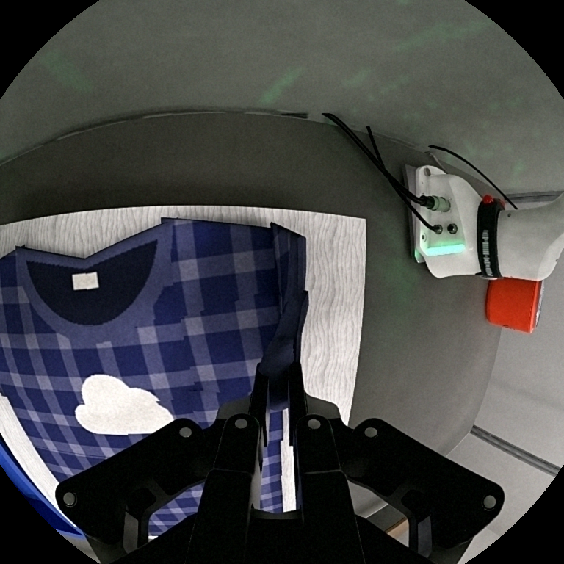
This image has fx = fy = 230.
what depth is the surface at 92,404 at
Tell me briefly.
133 mm or so.
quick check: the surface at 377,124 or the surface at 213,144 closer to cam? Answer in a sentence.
It's the surface at 213,144.
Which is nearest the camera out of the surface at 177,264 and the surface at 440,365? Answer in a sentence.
The surface at 177,264 sits closer.
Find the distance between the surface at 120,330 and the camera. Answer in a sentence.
The surface at 120,330 sits about 142 mm away.
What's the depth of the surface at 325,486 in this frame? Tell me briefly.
Close to 40 mm.
